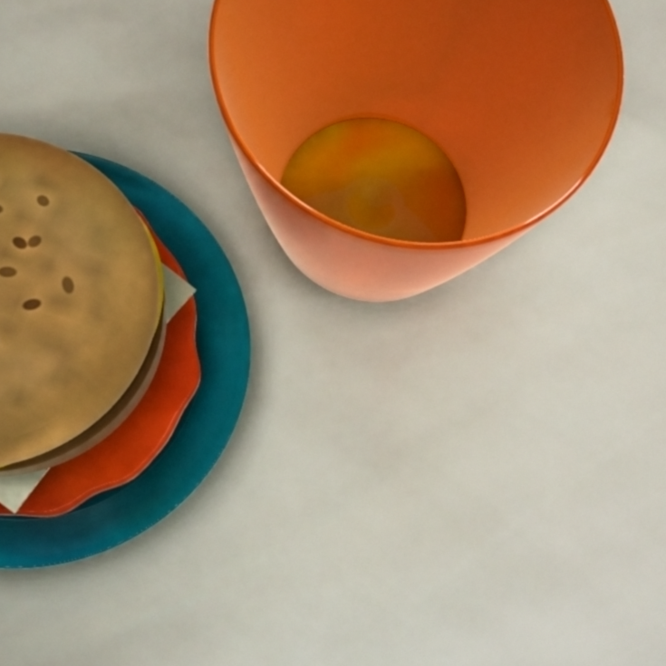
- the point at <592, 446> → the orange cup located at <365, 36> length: 11 centimeters
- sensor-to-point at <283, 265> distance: 27 centimeters
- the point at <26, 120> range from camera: 28 centimeters
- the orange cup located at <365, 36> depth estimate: 25 centimeters
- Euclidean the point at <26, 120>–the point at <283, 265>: 7 centimeters
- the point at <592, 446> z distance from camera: 27 centimeters
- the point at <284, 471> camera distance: 26 centimeters
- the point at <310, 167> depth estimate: 28 centimeters
